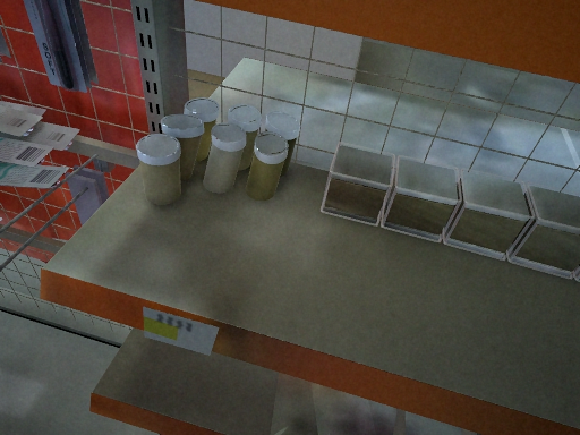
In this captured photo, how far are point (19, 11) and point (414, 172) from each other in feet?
2.12

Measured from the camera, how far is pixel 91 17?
23.99 inches

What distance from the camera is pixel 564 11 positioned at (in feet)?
0.56

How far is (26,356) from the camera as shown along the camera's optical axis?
46.74 inches

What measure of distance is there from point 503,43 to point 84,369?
1.31 meters

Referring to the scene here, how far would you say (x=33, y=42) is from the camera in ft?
2.22

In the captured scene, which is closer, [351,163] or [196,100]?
[351,163]

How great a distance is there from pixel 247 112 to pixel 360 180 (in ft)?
0.64

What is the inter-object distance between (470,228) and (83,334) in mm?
1192

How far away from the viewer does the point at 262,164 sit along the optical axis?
52.9cm

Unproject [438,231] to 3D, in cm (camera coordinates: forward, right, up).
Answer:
(53.9, 19.3, -1.8)

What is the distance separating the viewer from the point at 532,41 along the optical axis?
0.18m

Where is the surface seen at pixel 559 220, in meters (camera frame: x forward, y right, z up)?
(0.490, 0.318, -0.003)

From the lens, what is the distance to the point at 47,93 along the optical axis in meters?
0.74

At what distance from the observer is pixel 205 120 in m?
0.58

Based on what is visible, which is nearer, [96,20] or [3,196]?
[96,20]

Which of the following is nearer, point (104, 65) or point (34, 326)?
point (104, 65)
